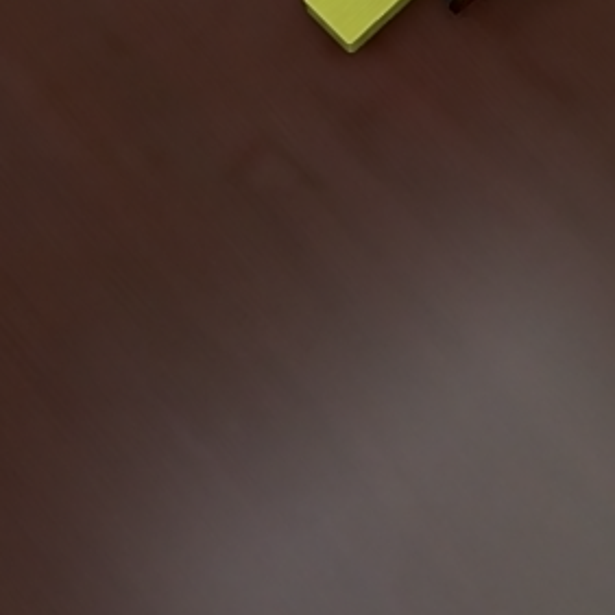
Depth estimate for the spot at (162, 203), please. Answer: 58.6 centimeters.
If I'm looking through this camera, how far away is the spot at (426, 472)? Answer: 56.3 centimeters.
Does the spot at (288, 131) lie beyond 25 centimeters of the camera? Answer: Yep.
What distance is the spot at (153, 282) from the camera at? Answer: 58.2 centimeters.
